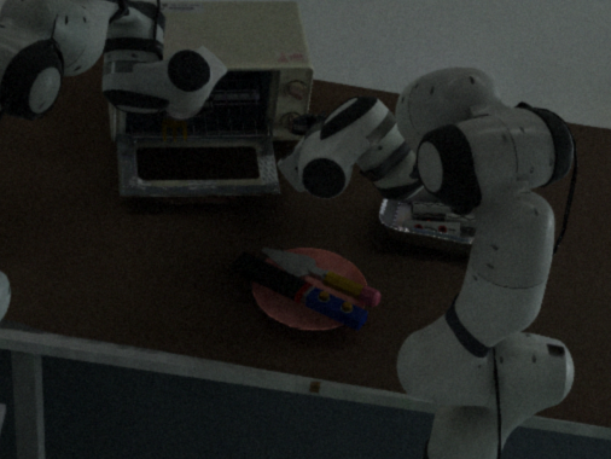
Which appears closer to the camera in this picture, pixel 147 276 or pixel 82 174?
pixel 147 276

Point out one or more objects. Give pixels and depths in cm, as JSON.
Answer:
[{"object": "pointed blade", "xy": [297, 261], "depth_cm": 254.3}, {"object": "blue handle", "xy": [333, 308], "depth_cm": 244.5}]

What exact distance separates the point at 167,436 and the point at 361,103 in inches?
46.73

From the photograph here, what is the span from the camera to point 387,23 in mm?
3166

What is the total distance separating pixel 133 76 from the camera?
2.398 m

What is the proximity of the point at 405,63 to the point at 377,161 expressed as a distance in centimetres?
77.7

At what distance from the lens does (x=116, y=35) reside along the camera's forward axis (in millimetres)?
2415

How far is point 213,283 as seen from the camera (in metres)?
2.536

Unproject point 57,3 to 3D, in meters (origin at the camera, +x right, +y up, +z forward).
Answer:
(-0.355, 0.324, 2.127)

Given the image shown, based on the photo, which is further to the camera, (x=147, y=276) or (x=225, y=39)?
(x=225, y=39)

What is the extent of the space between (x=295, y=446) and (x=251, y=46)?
980 mm

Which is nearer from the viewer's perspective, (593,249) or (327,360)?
(327,360)

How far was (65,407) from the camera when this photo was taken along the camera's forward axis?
3.272m

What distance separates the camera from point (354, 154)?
7.587 ft

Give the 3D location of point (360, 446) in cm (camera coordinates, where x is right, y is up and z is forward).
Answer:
(12.1, -47.9, 326.9)

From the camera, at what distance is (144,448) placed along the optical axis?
3208mm

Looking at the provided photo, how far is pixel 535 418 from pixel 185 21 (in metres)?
0.976

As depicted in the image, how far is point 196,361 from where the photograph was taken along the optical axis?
2.402 m
